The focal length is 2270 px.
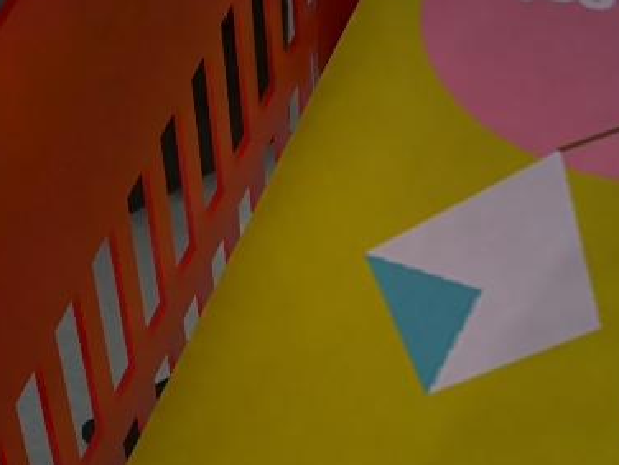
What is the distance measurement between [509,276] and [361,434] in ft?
0.140

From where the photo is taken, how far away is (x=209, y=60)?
0.429m

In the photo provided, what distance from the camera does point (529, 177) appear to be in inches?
15.54

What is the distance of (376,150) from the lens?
0.399 m

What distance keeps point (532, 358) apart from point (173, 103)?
0.283 feet

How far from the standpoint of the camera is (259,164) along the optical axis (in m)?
0.465

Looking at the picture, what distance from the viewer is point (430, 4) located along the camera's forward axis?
429 millimetres

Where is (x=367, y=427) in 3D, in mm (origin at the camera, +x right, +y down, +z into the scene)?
(9, 30, 354)

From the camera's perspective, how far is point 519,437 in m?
0.353

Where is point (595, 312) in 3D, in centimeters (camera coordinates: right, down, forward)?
(4.7, 1.3, 37.2)

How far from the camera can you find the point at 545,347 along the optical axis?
0.366 m

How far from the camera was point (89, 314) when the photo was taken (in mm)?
385

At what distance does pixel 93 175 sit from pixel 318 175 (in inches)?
1.65

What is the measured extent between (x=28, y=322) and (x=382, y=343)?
57mm

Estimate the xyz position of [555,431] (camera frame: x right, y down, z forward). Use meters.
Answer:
(0.038, 0.031, 0.354)

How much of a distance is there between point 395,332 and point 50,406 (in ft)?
0.192

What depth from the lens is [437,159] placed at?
0.398m

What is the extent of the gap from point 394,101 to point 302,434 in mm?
80
